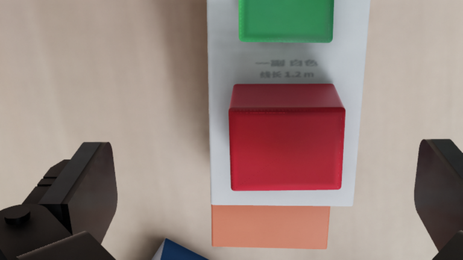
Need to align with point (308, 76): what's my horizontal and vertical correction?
Right by 0.018 metres, up by 0.010 metres.
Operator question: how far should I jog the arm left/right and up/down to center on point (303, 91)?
Right by 0.015 metres, up by 0.008 metres.
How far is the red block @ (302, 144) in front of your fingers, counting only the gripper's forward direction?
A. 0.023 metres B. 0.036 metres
A
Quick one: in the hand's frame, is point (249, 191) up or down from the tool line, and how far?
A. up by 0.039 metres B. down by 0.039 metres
B
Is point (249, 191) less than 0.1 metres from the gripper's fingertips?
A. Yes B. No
A
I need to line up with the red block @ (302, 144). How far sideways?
Right by 0.013 metres.
